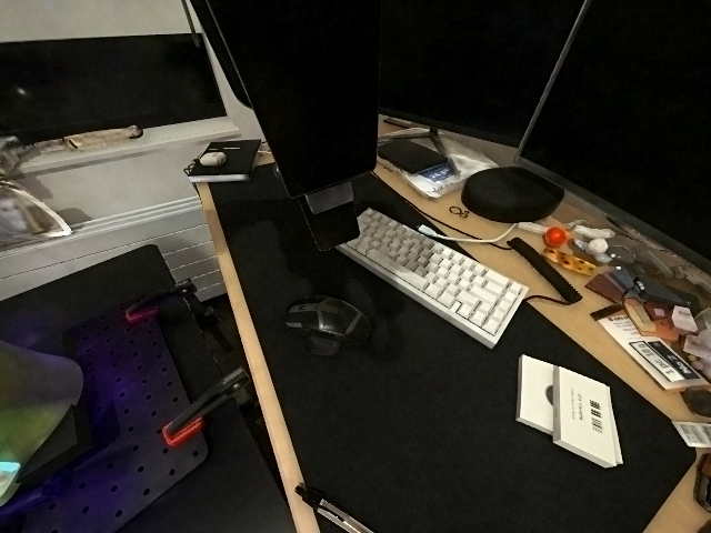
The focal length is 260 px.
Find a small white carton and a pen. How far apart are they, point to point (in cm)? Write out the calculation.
Small white carton: pixel (577, 420), depth ≈ 28.5 cm
Pen: pixel (344, 519), depth ≈ 24.4 cm
Gap across the image ≈ 25.9 cm
Depth gap = 28.5 - 24.4 = 4.1 cm
Total distance = √(gap across the image² + depth gap²) = √(25.9² + 4.1²) = 26.2 cm
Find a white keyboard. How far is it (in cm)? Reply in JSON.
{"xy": [417, 272], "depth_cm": 43.1}
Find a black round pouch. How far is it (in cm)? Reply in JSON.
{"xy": [517, 204], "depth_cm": 53.6}
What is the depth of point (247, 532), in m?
0.27
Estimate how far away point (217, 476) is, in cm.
29.9
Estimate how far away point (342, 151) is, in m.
0.07
